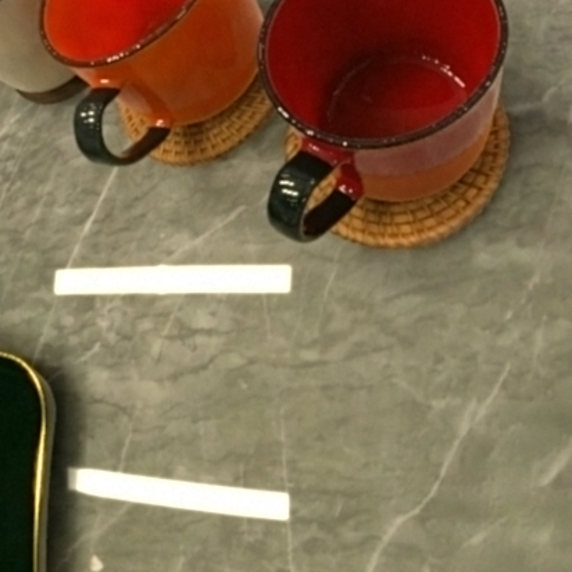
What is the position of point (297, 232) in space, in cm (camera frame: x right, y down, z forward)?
(0.4, -1.9, 21.8)

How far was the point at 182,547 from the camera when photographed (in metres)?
0.295

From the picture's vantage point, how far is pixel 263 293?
0.299 metres

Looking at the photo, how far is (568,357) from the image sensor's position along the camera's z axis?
0.254m

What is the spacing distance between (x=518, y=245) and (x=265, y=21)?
0.152 m

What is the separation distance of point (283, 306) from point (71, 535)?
18.0cm

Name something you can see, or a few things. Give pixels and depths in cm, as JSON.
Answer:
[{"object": "orange cup", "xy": [154, 17], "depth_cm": 32.1}, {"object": "red cup", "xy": [394, 79], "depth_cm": 27.9}]

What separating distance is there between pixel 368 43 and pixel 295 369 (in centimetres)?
15.9

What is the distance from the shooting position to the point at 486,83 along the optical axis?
18.7 cm

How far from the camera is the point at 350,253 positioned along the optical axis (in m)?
0.289

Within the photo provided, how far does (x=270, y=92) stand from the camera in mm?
208

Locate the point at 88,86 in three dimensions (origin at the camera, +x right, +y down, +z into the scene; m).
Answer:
(-0.125, -0.120, 0.348)

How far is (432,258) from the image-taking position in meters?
0.278

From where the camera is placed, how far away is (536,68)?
0.908 ft

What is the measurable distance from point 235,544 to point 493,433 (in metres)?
0.141
